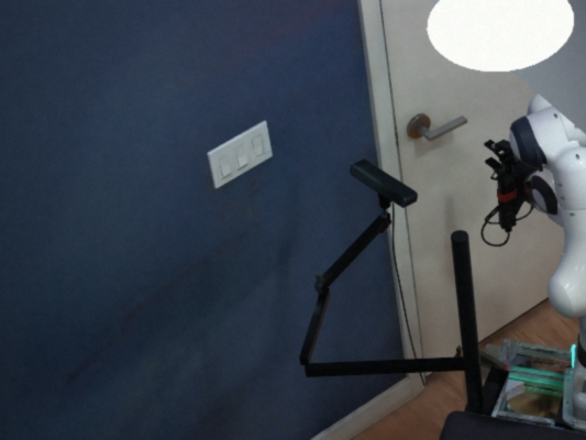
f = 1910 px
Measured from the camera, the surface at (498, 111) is 4.85 metres away.
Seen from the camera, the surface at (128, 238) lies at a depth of 4.30 metres.
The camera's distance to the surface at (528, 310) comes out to 5.43 metres.
